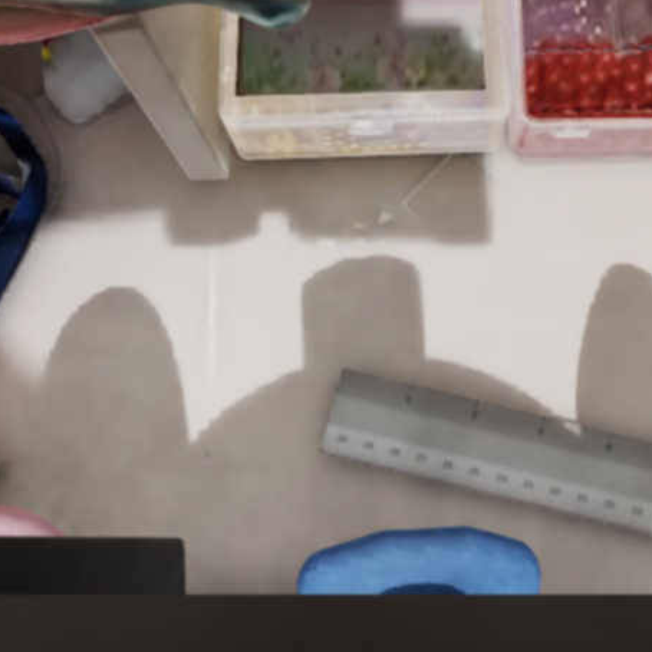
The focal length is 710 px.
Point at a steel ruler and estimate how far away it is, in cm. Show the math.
Position in the image: (646, 473)
Opposite edges: (505, 499), (526, 412)
Apparent size = √((526 - 505)² + (499 - 412)²) = 89 px
True size ≈ 3.3 cm
Distance from the camera = focal length × true size / apparent size = 710 × 3.3 / 89 = 26.3 cm
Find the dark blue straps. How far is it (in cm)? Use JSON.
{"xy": [0, 239], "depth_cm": 27.3}
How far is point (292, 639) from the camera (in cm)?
1.9
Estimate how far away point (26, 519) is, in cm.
15.1
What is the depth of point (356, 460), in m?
0.261
